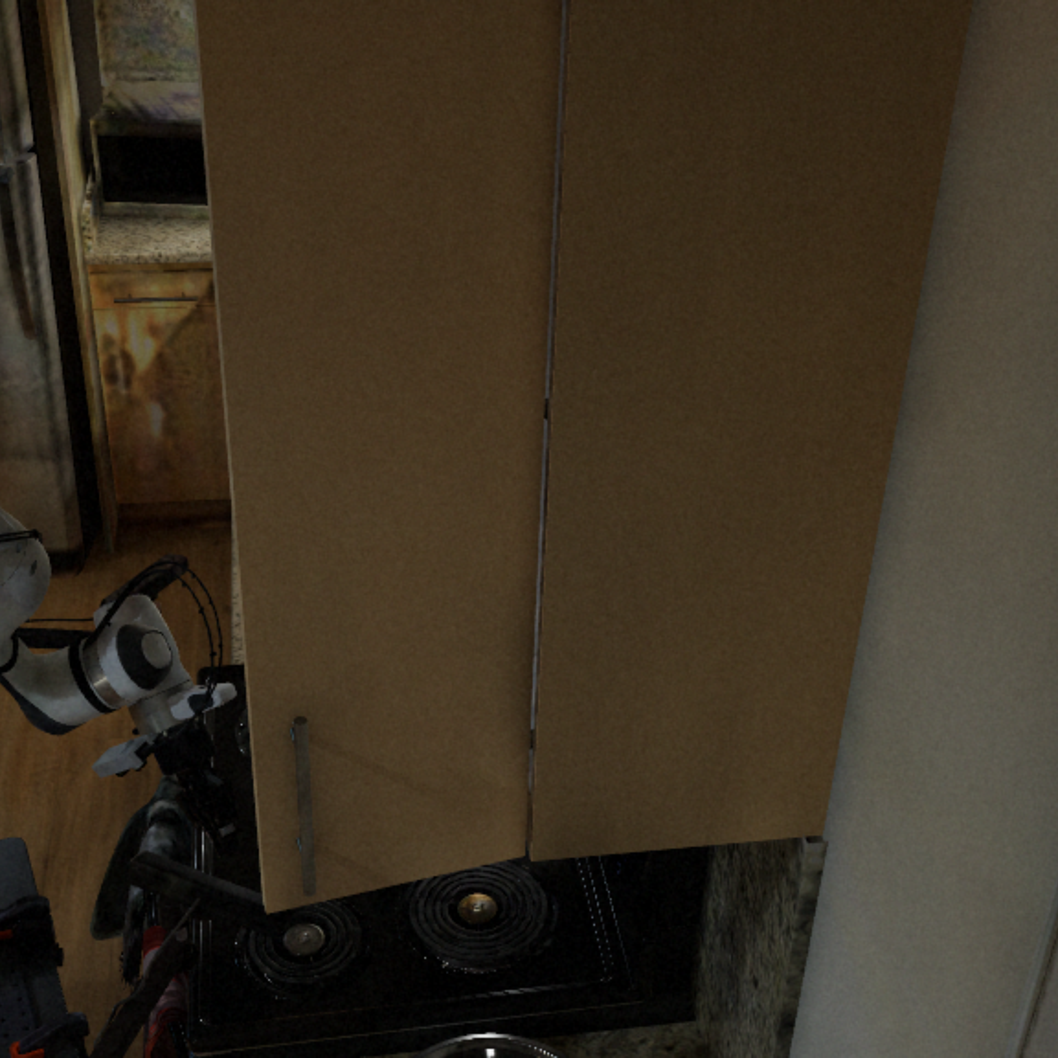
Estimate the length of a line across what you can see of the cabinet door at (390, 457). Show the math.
Physical span ≈ 25.7 cm
Edge pixels: (227, 457), (541, 457)
Span in the image = 541 − 227 = 314 px
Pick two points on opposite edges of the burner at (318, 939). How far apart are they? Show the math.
Physical span ≈ 14.4 cm
Edge pixels: (262, 972), (356, 918)
Span in the image = √((356 − 262)² + (972 − 918)²) = 108 px
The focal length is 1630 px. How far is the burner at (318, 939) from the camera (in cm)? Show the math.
Depth = focal length × physical span / span in the image = 1630 × 14.4 / 108 = 217.3 cm
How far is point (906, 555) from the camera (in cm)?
138.2
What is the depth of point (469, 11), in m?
1.130
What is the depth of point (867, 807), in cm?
151.1
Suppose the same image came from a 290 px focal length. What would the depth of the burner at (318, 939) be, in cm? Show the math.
Depth = focal length × physical span / span in the image = 290 × 14.4 / 108 = 38.7 cm
